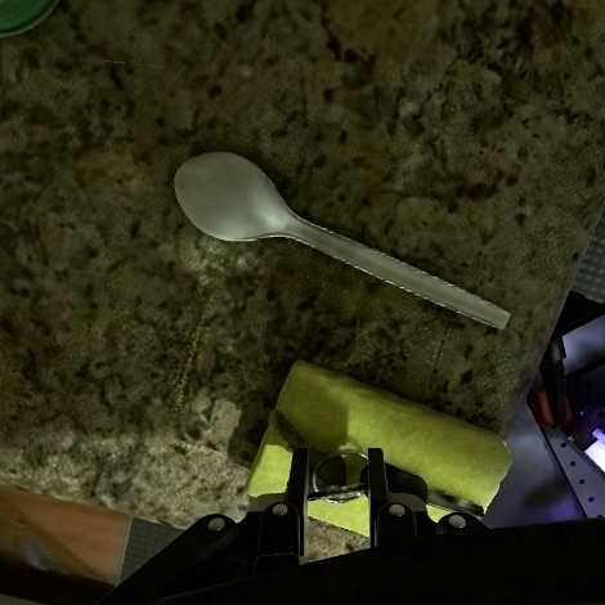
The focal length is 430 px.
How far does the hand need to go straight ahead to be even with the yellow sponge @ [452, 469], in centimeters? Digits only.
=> 2.0
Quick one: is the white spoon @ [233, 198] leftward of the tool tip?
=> yep
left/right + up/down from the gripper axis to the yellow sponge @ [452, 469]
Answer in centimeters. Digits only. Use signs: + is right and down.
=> [5.4, 1.3]
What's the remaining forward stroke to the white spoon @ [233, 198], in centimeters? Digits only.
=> 2.6
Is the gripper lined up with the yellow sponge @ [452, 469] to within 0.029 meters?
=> nope
